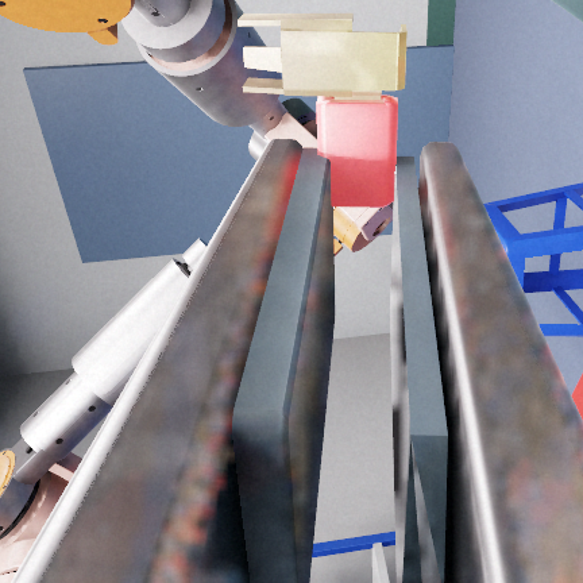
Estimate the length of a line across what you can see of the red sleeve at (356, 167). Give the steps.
Real size ≈ 1.1 cm
Endpoints: (356, 99), (356, 207)
Apparent size = 207 - 99 = 108 px
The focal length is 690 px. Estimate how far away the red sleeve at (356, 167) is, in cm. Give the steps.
Distance from the camera = focal length × real size / apparent size = 690 × 1.1 / 108 = 7.0 cm
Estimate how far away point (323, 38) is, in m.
0.063
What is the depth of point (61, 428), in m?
0.536
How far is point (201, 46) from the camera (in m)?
0.365
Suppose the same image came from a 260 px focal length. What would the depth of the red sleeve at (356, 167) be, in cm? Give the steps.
Distance from the camera = focal length × real size / apparent size = 260 × 1.1 / 108 = 2.6 cm
